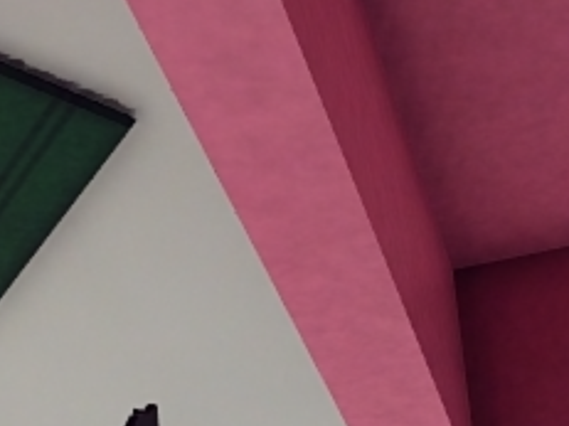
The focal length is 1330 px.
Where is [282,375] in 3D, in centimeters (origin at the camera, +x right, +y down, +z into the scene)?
(-0.1, 5.0, 40.8)

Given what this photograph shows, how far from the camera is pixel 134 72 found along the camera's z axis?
1.036ft

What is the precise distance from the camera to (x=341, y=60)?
0.810 ft

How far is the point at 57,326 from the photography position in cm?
38.7

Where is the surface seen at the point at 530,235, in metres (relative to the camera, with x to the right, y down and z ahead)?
(0.066, 0.006, 0.353)

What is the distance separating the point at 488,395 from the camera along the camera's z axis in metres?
0.334

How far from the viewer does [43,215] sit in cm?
34.5

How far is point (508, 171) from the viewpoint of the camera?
1.098 ft

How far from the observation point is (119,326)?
0.388 meters

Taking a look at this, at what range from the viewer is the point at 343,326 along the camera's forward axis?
263 mm

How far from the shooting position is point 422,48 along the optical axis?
30.4cm

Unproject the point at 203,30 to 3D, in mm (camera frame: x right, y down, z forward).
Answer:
(-12, -28, 207)
